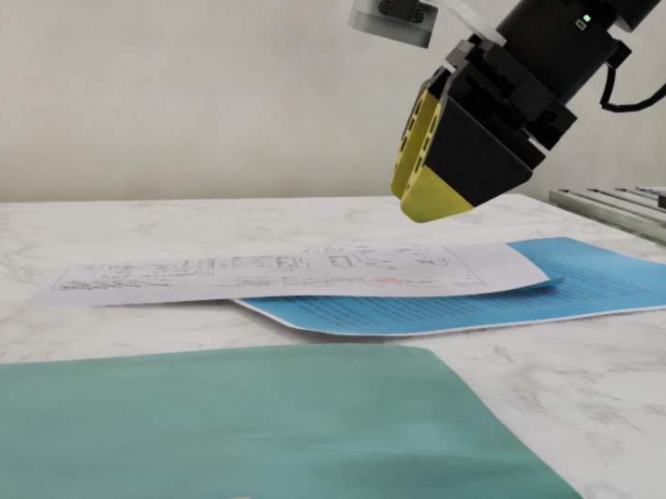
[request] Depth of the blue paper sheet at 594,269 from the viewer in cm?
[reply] 81.3 cm
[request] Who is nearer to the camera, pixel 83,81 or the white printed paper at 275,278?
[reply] the white printed paper at 275,278
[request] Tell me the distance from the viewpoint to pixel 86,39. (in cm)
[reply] 117.8 cm
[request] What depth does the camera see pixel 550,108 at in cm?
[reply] 67.9 cm
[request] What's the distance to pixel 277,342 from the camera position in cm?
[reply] 64.2 cm
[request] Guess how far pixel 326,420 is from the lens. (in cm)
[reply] 50.1 cm
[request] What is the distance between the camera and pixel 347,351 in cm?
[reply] 59.8 cm
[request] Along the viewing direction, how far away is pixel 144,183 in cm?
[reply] 120.9 cm
